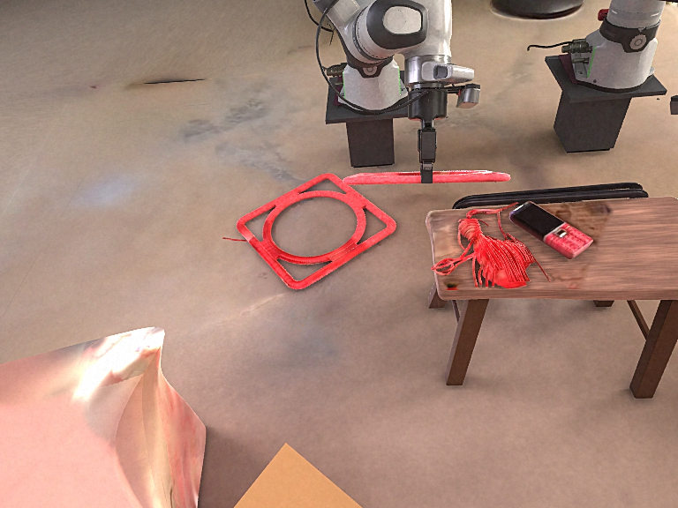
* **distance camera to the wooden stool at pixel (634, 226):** 0.743 m
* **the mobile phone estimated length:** 0.121 m
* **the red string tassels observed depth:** 0.704 m
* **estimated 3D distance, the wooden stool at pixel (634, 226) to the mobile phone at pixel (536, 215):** 0.151 m
